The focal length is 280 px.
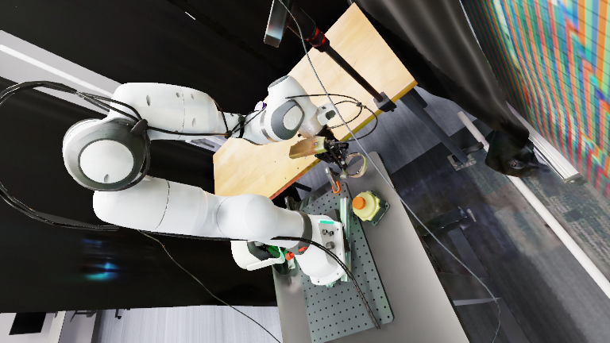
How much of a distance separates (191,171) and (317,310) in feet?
3.76

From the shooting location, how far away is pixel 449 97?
1.60 metres

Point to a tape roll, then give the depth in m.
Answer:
(363, 167), 0.856 m

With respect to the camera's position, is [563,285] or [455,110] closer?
[563,285]

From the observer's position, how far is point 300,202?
1135mm

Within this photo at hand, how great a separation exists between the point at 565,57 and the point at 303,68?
1018 millimetres

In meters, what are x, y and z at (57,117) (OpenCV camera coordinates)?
(-1.160, -0.255, 1.299)

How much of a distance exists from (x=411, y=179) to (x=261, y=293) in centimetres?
111.2

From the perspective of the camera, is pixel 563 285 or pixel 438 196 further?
pixel 438 196

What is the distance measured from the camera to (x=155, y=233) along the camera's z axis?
0.59m

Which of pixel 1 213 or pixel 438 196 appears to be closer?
pixel 1 213

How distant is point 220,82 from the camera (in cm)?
169.6

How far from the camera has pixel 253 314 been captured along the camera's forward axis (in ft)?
7.74

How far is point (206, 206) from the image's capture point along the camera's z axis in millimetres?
619

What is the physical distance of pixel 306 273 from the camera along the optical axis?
851mm

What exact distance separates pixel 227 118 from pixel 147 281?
0.84 m

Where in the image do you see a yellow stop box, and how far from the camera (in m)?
(368,206), 0.836 m

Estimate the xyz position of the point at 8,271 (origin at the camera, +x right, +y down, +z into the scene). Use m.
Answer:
(-0.935, 0.317, 0.873)

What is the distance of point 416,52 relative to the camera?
129.7cm
